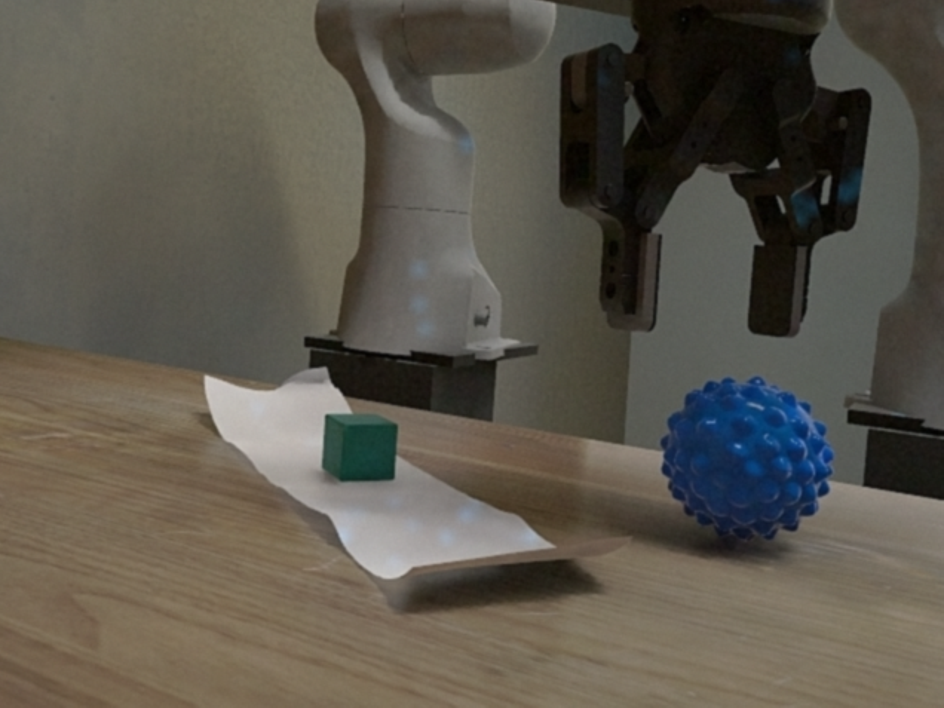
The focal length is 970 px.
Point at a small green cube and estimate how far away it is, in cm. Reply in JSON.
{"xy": [349, 460], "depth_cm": 42.6}
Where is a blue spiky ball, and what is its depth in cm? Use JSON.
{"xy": [731, 432], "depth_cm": 36.5}
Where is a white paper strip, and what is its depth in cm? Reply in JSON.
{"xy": [276, 443], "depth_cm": 50.2}
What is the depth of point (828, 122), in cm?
40.2
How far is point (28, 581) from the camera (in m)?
0.291
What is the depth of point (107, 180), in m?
1.300
